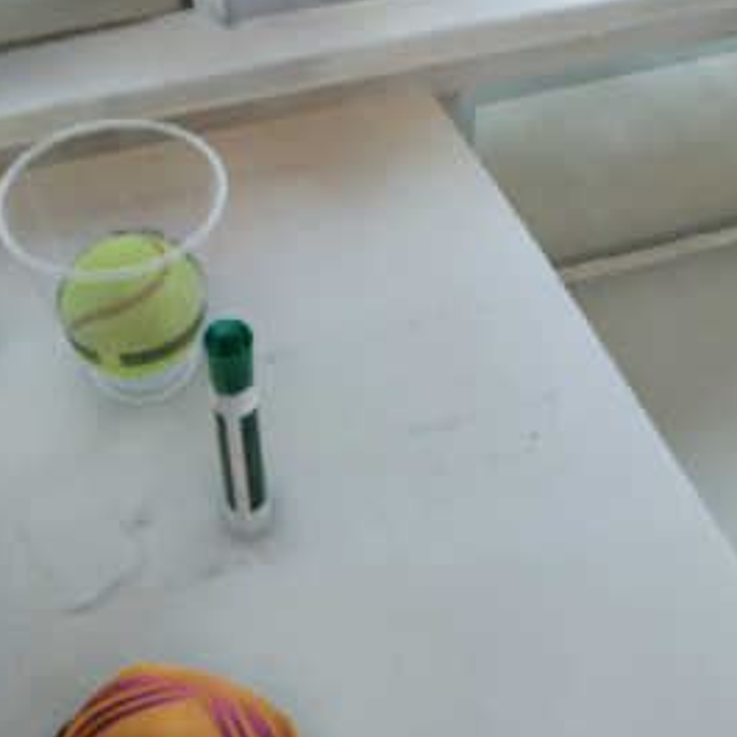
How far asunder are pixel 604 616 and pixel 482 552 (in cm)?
5.1

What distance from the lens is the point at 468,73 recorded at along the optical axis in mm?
652

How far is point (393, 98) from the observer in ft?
2.11

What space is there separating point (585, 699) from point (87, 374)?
0.26 m

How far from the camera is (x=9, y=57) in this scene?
54.7 centimetres

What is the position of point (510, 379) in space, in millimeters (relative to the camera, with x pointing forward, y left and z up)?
(513, -66, -3)

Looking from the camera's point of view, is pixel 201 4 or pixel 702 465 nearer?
pixel 201 4

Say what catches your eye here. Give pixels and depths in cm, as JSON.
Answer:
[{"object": "clear plastic container", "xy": [107, 198], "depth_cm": 48.2}, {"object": "marker", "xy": [235, 415], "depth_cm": 39.7}]

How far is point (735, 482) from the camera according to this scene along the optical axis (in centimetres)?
74.1

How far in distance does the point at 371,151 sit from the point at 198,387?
7.45 inches

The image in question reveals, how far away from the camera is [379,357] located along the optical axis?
520 millimetres

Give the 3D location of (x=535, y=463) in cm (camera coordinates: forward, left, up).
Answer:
(48.6, -7.2, -3.9)

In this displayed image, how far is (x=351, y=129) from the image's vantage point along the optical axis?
24.61 inches

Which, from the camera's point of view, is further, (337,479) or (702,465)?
(702,465)

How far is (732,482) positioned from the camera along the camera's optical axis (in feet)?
2.43

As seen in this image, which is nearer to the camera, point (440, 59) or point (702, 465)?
point (440, 59)

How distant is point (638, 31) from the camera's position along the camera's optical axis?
67.0cm

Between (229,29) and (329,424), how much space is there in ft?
0.75
